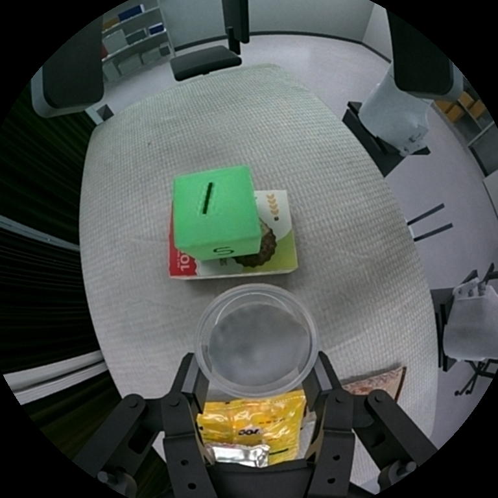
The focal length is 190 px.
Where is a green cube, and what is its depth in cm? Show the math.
Position in the image: (218, 212)
Edge pixels: (173, 219), (257, 208)
Size in the image = sqrt((257 - 173)^2 + (219 - 208)^2) = 85 px
Actual size ≈ 7.0 cm
Depth = focal length * actual size / size in the image = 190 * 7.0 / 85 = 15.6 cm
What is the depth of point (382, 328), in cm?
23.2
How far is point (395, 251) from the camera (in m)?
0.257
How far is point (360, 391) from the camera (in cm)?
18.5
